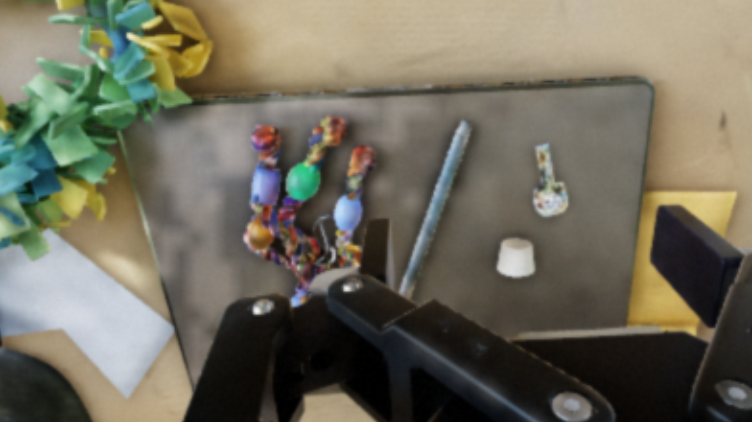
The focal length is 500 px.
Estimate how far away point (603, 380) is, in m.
0.09
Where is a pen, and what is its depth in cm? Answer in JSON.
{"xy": [444, 192], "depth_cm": 34.4}
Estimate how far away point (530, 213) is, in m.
0.36
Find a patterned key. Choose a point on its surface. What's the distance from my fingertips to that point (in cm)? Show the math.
Where the fingertips would meet: at (517, 222), depth ≈ 17.5 cm
Patterned key: at (549, 204), depth ≈ 35.9 cm
Ahead = object depth − fingertip depth = 35.9 − 17.5 = 18.4 cm
Right of the fingertips ≈ 5.0 cm
Down from the fingertips ≈ -0.3 cm
Total distance = √(ahead² + right² + down²) = √(18.4² + 5.0² + (-0.3)²) = 19.1 cm
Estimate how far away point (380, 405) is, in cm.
11.0
